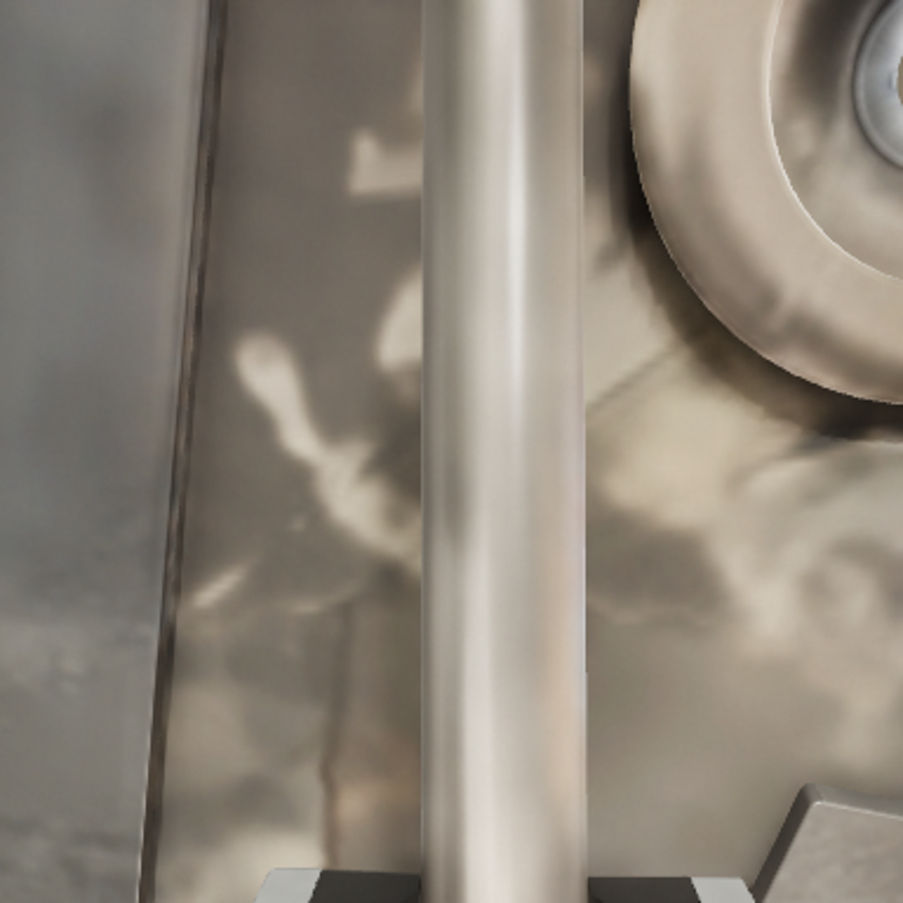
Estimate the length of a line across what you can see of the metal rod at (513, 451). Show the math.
True span ≈ 1.3 cm
Edge pixels: (420, 451), (584, 451)
Span in pixels = 584 − 420 = 164 px
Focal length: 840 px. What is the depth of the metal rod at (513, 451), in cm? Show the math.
Depth = focal length × true span ÷ span in pixels = 840 × 1.3 ÷ 164 = 6.7 cm
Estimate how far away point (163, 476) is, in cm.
12.9
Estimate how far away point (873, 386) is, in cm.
11.5
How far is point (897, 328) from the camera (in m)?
0.11
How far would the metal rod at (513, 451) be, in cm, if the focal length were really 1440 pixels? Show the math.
Depth = focal length × true span ÷ span in pixels = 1440 × 1.3 ÷ 164 = 11.4 cm
